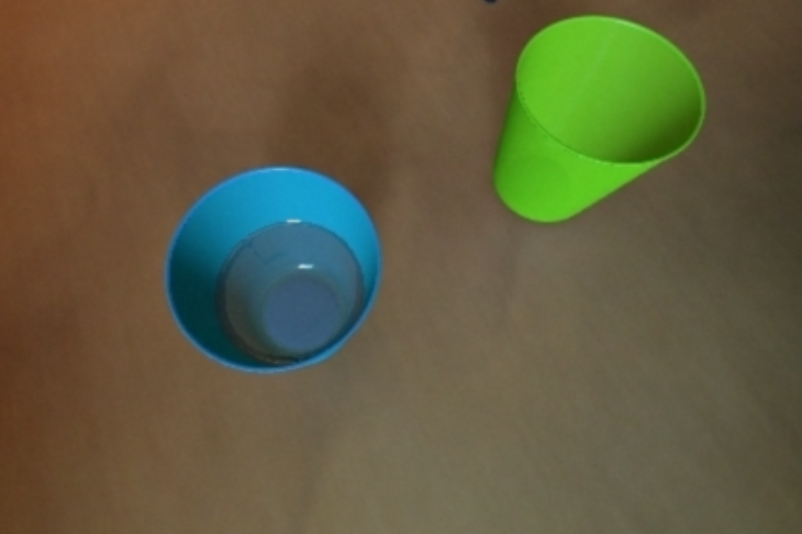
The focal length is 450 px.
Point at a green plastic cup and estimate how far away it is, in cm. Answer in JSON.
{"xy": [577, 138], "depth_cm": 26.1}
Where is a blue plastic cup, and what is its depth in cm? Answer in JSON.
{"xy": [267, 270], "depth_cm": 20.3}
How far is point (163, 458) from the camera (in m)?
0.216
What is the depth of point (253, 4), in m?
0.321
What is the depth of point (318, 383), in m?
0.228
